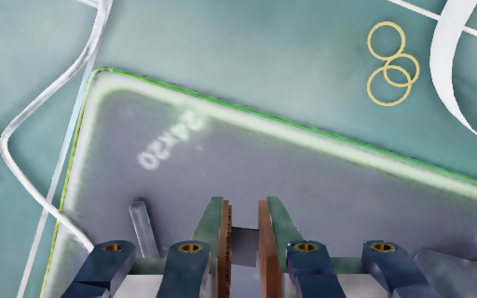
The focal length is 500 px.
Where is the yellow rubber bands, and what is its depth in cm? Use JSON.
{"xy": [416, 74], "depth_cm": 25.1}
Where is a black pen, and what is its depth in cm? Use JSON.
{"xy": [143, 239], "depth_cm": 27.6}
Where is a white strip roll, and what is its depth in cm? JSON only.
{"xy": [453, 23], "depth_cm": 22.8}
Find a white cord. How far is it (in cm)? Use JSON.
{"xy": [19, 175], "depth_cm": 26.4}
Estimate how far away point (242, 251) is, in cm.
17.9
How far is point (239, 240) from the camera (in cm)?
17.8
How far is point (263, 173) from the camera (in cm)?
27.2
